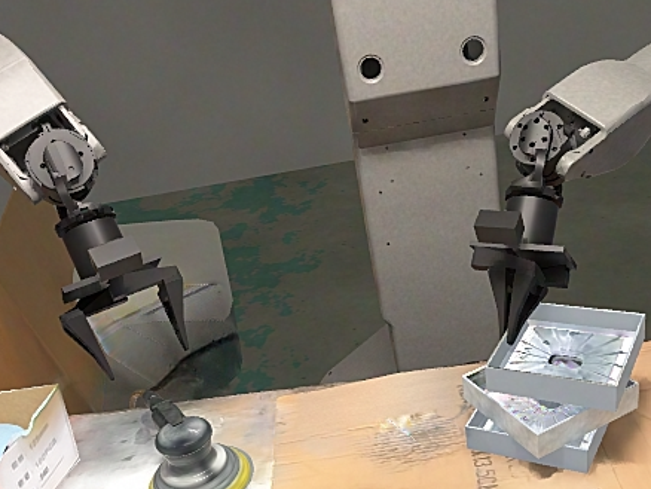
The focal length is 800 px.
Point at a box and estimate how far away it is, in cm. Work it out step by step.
Pixel: (589, 341)
Edges: (499, 342), (634, 363)
Apparent span = √((634 - 499)² + (363 - 342)²) = 137 px
Actual span ≈ 13.7 cm
Depth = focal length · actual span / apparent span = 800 · 13.7 / 137 = 80.0 cm
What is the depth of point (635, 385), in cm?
82.2
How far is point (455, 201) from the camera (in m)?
1.088
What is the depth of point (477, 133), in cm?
104.0
